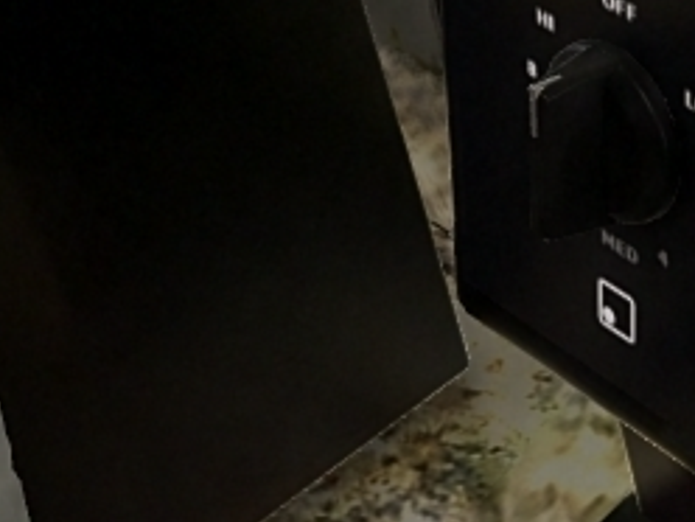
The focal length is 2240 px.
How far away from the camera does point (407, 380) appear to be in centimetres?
82.1

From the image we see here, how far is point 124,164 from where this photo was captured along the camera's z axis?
70.1 cm

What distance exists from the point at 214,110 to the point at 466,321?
20.2 centimetres

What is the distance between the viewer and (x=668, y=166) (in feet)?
1.608

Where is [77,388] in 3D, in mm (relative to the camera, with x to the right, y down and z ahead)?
(-86, 41, 729)

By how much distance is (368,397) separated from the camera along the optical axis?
812 millimetres

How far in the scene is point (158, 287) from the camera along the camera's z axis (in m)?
0.731

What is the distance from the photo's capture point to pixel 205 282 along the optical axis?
742 millimetres

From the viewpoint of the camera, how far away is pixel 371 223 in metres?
0.775

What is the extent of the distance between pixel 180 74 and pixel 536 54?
199 millimetres

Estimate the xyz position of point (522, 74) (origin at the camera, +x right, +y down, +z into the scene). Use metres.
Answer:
(0.042, -0.044, 0.532)

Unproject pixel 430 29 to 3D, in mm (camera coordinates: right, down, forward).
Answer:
(30, -85, 826)

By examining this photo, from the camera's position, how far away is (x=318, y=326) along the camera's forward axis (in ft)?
2.564

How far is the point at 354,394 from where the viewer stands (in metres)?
0.807
